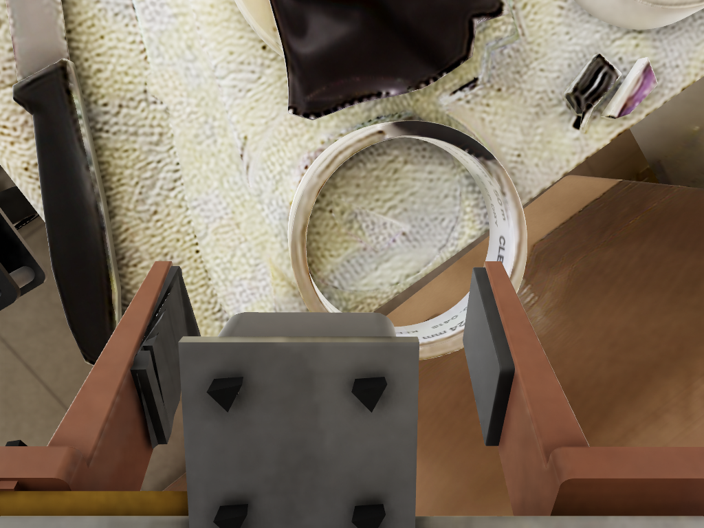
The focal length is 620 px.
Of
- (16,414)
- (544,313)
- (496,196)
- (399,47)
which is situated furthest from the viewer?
(16,414)

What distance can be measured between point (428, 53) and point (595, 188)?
78.9 cm

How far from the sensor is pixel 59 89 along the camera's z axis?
221mm

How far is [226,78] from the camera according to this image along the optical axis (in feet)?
0.787

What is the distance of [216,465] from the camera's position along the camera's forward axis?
0.237 feet

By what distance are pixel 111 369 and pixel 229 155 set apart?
0.453ft

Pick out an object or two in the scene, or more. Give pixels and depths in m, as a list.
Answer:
- black handled knife [67, 235]: 0.232 m
- clear tape roll [496, 183]: 0.236 m

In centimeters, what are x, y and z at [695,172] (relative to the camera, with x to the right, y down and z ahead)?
(57.6, -15.4, 103.5)

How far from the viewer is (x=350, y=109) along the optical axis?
0.249 metres

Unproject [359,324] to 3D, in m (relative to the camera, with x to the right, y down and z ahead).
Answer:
(0.001, 0.008, 0.081)

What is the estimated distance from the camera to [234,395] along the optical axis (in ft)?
0.224

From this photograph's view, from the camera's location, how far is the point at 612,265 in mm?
727

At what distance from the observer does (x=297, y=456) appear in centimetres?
7.2

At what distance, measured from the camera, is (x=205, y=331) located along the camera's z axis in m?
0.258

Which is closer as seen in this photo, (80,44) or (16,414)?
(80,44)

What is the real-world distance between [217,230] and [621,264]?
0.593 m

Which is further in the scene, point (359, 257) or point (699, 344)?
point (699, 344)

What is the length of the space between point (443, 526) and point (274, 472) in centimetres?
2.9
